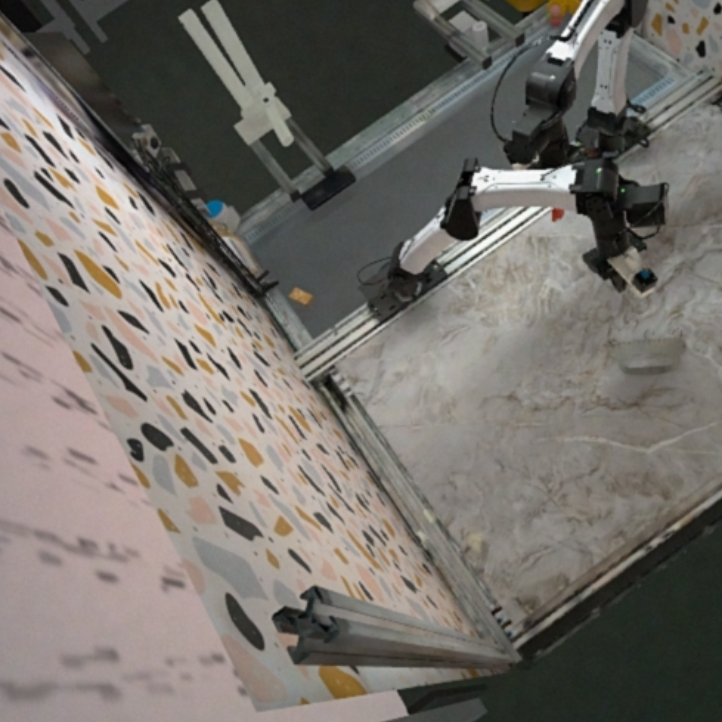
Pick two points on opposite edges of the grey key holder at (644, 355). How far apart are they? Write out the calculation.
True size ≈ 13.9 cm
Edges: (617, 360), (686, 348)
Size in pixels = sqrt((686 - 617)^2 + (360 - 348)^2) = 70 px
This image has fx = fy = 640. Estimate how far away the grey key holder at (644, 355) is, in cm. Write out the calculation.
Distance from the camera = focal length * true size / size in pixels = 640 * 13.9 / 70 = 127.1 cm
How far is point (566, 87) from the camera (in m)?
1.138
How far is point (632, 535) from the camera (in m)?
1.206
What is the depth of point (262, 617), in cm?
42.2
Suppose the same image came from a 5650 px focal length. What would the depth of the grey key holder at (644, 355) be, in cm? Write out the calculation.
Distance from the camera = focal length * true size / size in pixels = 5650 * 13.9 / 70 = 1121.9 cm
